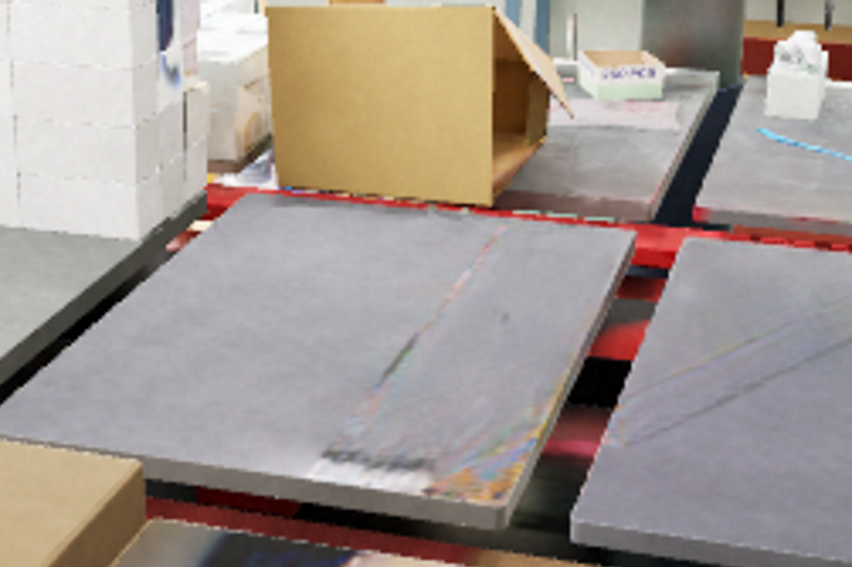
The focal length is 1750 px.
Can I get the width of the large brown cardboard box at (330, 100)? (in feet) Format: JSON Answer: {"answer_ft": 0.7}
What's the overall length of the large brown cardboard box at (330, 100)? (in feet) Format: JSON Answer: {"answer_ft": 1.2}
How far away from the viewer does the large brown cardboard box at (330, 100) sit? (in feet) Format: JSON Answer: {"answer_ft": 6.5}
